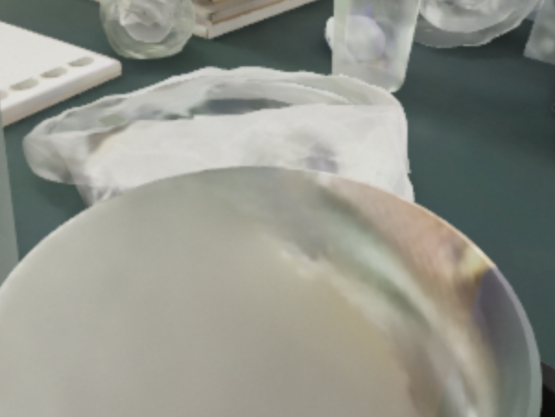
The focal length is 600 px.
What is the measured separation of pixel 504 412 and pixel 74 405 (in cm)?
8.6

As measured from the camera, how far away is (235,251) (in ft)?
0.468

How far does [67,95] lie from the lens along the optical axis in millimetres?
455

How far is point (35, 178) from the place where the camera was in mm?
367

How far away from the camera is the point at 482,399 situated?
0.108 meters

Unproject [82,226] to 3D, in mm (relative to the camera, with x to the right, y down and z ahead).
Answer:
(-38, 3, 116)

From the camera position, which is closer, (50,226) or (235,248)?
(235,248)

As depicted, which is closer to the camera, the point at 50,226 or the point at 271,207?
the point at 271,207

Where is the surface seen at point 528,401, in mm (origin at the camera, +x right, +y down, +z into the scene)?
(35, 27, 84)

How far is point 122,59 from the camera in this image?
522 mm

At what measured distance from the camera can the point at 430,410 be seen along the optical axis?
133 mm

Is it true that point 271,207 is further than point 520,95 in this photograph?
No

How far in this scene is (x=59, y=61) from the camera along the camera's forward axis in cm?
48.1

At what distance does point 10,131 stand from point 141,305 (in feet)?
1.067

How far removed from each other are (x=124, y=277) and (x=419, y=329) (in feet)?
0.214

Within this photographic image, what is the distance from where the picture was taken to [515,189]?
0.369 meters
